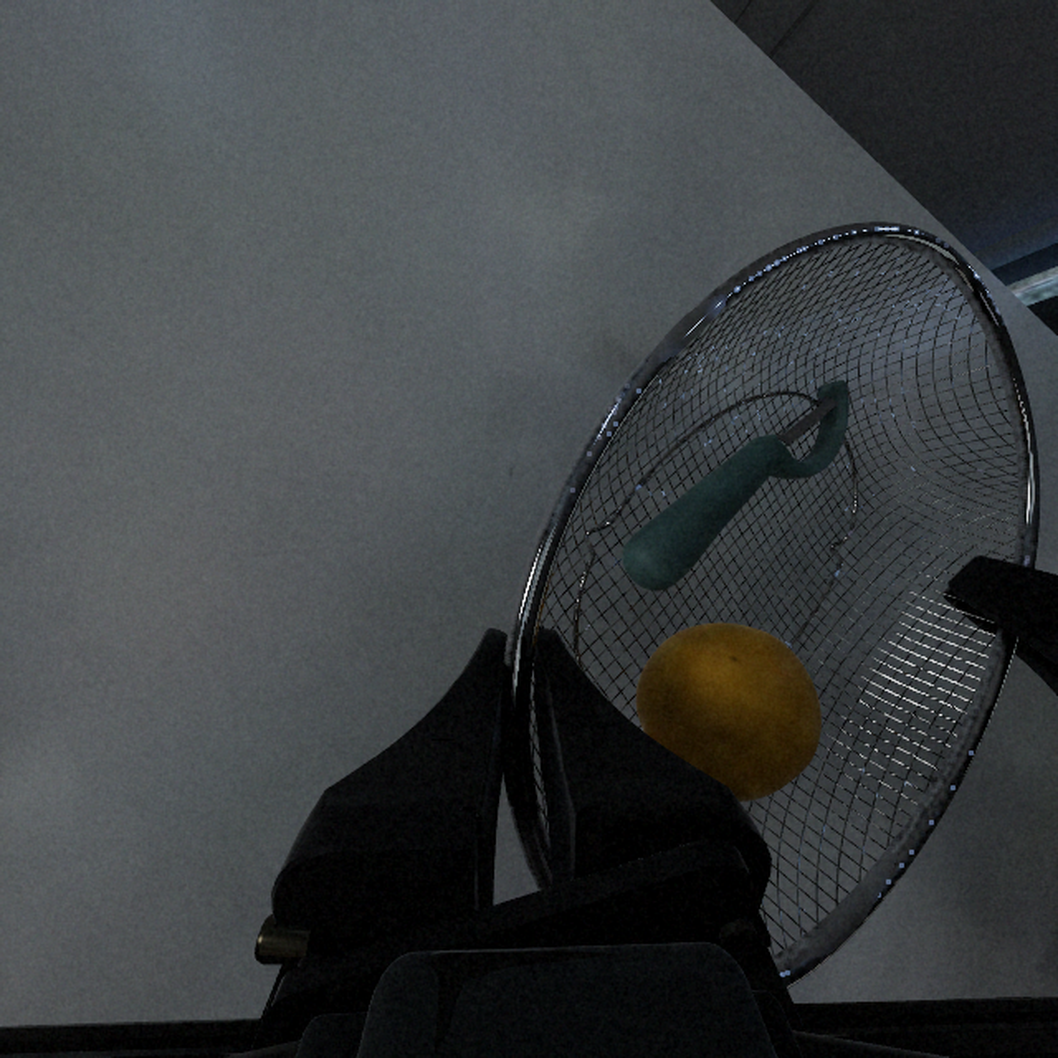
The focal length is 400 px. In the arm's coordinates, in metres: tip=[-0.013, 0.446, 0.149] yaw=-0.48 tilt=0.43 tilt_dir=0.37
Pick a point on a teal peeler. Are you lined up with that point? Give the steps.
Teal peeler: at (711, 503)
Going straight down, the gripper lands at: (463, 602)
Gap right in the picture ≈ 0.086 m
Gap up in the picture ≈ 0.050 m
Picture right, in the arm's axes = (cos(yaw), sin(yaw)) = (cos(-0.48), sin(-0.48)) = (0.887, -0.462)
Picture up, in the arm's axes = (-sin(yaw), cos(yaw)) = (0.462, 0.887)
Move = gap right * picture right + gap up * picture up = 0.086 * (0.887, -0.462) + 0.050 * (0.462, 0.887) = (0.099, 0.005) m
Target = tip + move = (-0.013, 0.446) + (0.099, 0.005) = (0.086, 0.451) m
Length of the move = sqrt(0.099^2 + 0.005^2) = 0.099 m
Lined up (within 0.02 m)? 0.099 >= 0.02, so no
